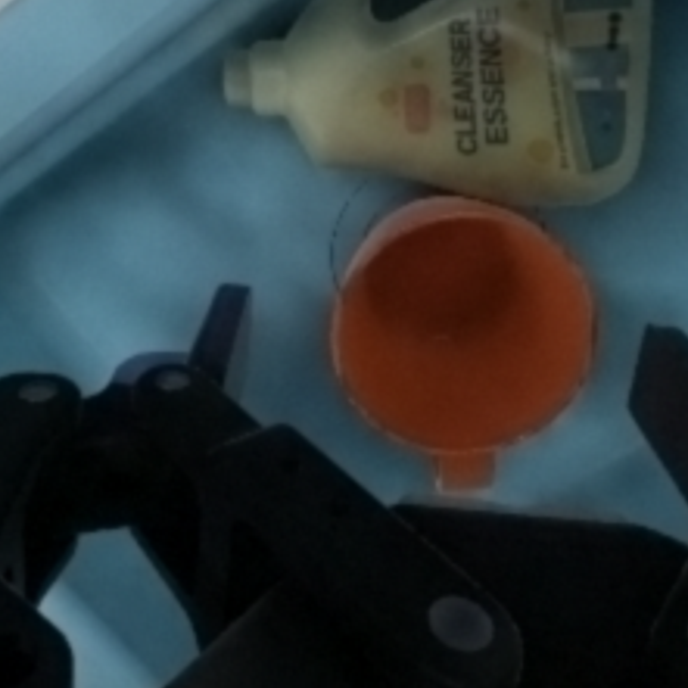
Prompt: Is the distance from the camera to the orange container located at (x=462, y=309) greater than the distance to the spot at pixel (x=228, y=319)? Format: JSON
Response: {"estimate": true}

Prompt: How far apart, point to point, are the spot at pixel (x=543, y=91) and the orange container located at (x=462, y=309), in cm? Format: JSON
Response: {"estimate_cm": 7.0}

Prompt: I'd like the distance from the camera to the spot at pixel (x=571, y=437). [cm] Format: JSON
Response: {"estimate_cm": 22.3}

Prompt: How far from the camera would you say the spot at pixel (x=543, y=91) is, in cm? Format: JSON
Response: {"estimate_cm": 15.0}

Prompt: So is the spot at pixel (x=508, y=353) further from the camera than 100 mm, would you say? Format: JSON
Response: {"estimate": true}

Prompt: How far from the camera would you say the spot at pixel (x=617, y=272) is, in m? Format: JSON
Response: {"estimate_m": 0.201}

